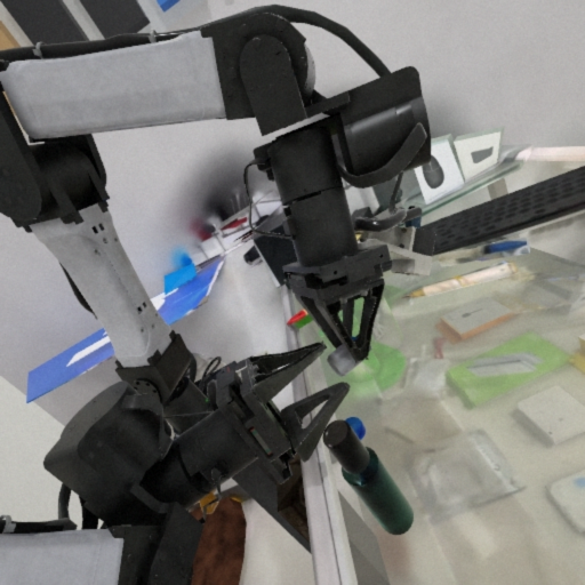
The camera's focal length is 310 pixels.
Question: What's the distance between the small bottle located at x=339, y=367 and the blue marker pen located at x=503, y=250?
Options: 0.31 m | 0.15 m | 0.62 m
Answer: 0.31 m

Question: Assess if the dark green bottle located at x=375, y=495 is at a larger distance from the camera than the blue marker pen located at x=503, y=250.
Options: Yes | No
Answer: No

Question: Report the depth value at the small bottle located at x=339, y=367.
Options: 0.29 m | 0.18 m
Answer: 0.29 m

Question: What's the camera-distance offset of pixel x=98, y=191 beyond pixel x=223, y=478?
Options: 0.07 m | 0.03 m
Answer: 0.07 m

